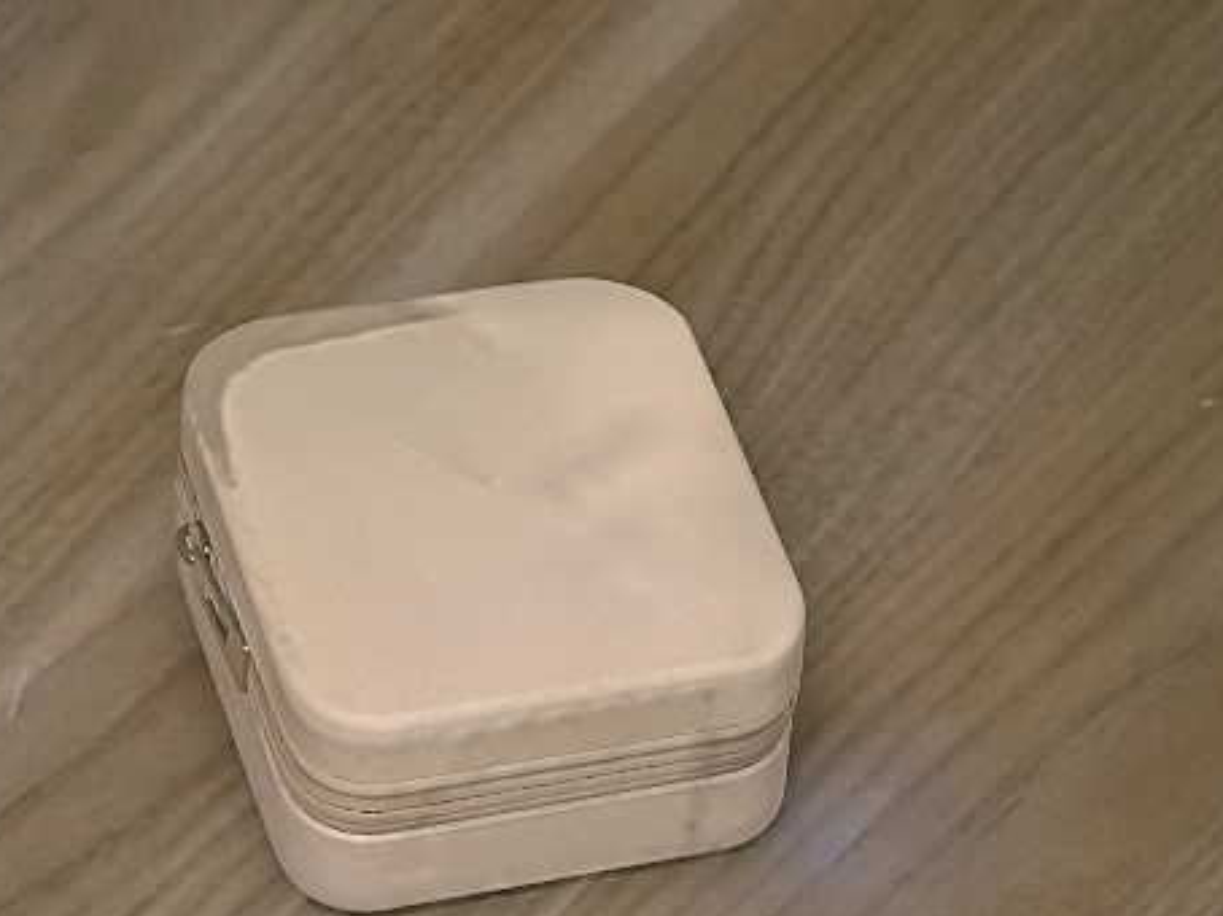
Tell me if the pale jewelry box is wider than 0.21 metres. Answer yes or no.
no
Give me the range from the camera to the pale jewelry box. Roughly is fine.
1.6 metres
